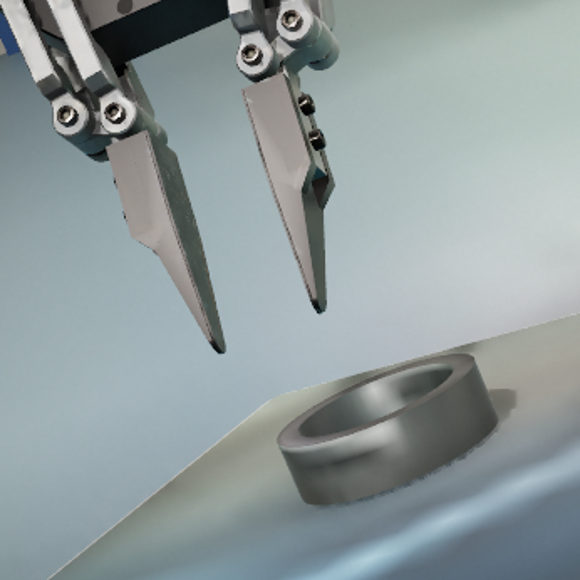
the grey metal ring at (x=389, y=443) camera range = 645 mm
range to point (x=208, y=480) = 736 mm
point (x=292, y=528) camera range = 652 mm
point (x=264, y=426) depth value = 771 mm
